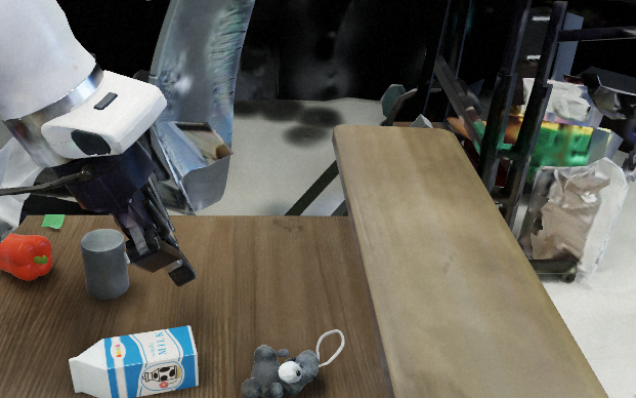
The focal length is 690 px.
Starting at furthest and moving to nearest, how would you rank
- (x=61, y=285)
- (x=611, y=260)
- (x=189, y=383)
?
(x=611, y=260)
(x=61, y=285)
(x=189, y=383)

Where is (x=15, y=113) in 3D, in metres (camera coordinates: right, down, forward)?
(-0.228, -0.065, 0.523)

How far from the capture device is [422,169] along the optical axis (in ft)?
2.416

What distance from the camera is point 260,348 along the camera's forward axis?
2.028 feet

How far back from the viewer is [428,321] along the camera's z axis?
0.516m

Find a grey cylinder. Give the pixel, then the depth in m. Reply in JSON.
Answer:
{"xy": [114, 283], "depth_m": 0.713}

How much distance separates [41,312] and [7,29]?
0.320 meters

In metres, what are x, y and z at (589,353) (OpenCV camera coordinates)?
(0.697, 0.396, 1.748)

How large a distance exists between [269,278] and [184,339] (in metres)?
0.168

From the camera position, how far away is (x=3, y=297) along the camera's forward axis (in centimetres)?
71.4

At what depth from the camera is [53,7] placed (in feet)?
1.697

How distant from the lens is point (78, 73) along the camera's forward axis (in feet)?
1.742

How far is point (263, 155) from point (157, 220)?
199.2 centimetres

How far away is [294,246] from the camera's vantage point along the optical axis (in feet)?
2.700

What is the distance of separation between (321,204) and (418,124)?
1.473 metres

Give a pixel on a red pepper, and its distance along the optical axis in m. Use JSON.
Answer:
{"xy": [30, 248], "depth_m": 0.721}

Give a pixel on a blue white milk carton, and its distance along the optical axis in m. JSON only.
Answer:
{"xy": [134, 373], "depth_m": 0.591}

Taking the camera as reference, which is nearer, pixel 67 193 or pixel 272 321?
pixel 272 321

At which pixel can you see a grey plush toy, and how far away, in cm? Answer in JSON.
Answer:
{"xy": [263, 369], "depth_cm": 60.9}

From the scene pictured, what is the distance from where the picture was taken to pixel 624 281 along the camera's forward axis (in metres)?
2.034
